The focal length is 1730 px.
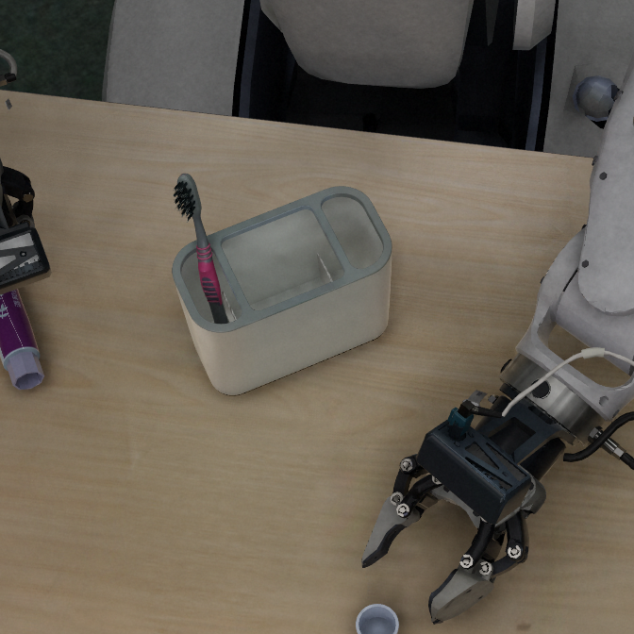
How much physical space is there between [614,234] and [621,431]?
0.623ft

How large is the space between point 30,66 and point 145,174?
0.847 metres

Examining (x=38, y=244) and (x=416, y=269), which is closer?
(x=38, y=244)

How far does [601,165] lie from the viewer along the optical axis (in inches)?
45.31

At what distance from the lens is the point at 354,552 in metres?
1.224

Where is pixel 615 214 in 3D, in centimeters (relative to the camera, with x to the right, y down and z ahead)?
(19.6, -6.7, 113.5)

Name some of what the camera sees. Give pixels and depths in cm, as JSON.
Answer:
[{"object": "white toothbrush holder", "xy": [304, 253], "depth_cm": 129.2}]

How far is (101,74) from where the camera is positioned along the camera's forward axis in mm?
2167

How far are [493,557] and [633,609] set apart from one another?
11.0cm

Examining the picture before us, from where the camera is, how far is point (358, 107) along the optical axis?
5.868ft

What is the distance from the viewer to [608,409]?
1.147 metres

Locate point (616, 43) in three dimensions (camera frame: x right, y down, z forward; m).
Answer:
(0.294, -0.268, 1.694)

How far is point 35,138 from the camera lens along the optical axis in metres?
1.407

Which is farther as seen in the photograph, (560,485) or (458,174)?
(458,174)

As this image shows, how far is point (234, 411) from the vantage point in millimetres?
1281

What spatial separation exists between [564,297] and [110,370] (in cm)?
35.6

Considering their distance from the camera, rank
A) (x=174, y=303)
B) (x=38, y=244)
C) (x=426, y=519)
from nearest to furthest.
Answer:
(x=38, y=244)
(x=426, y=519)
(x=174, y=303)

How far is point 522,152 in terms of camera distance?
4.524 ft
